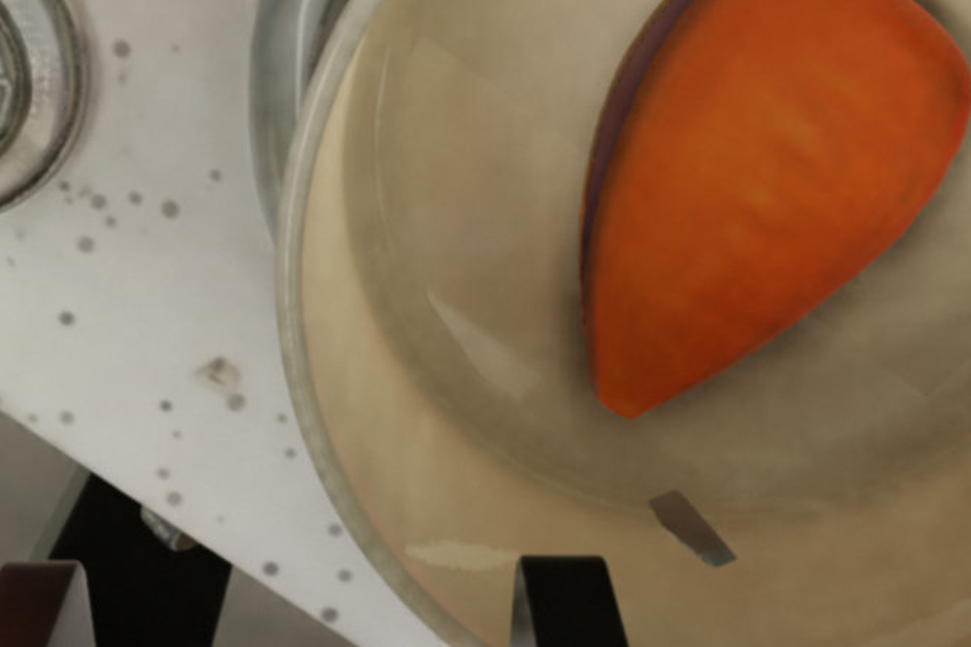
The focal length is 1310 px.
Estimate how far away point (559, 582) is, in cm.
10.2
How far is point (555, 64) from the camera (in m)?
0.19
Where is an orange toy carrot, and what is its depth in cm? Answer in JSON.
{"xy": [777, 198], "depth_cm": 17.4}
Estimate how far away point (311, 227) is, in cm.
15.0
